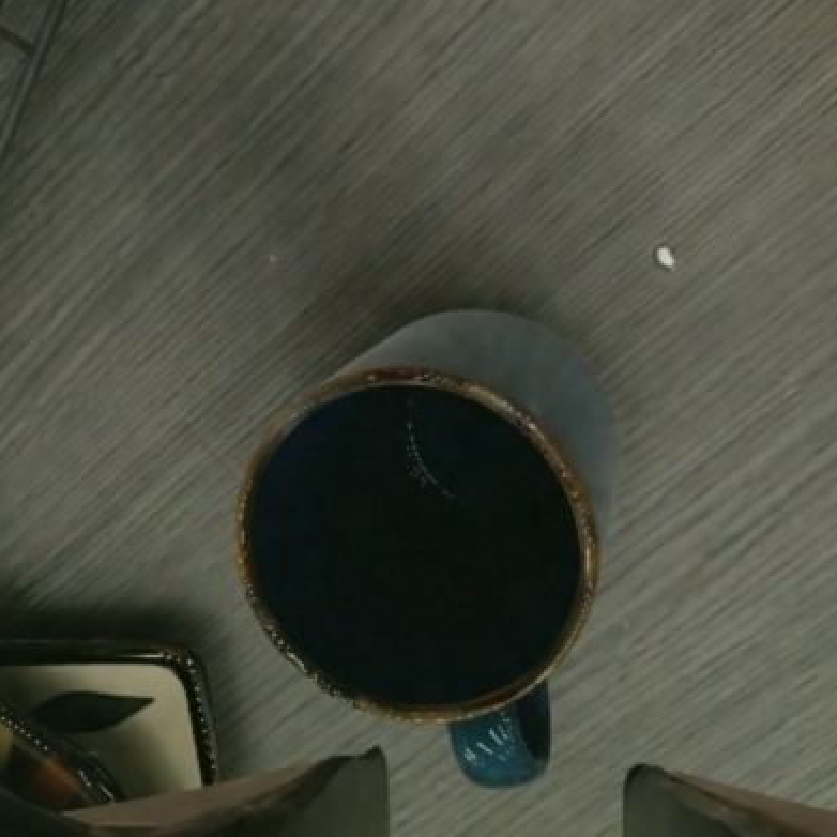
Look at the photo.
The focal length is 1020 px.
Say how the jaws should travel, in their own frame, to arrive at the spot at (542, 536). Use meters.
right 0.011 m, then down 0.056 m, then forward 0.119 m
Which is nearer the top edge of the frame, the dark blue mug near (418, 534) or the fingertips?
the dark blue mug near (418, 534)
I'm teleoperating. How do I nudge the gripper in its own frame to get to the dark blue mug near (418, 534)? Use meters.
left 0.017 m, then down 0.058 m, then forward 0.123 m
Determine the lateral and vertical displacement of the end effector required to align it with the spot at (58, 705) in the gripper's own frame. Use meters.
left 0.114 m, then down 0.117 m
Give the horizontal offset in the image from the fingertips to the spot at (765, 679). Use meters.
right 0.067 m
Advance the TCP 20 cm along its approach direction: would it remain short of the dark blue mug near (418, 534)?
nope
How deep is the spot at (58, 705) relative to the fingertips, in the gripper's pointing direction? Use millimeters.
about 131 mm
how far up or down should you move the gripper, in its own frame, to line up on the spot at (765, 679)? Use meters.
down 0.098 m
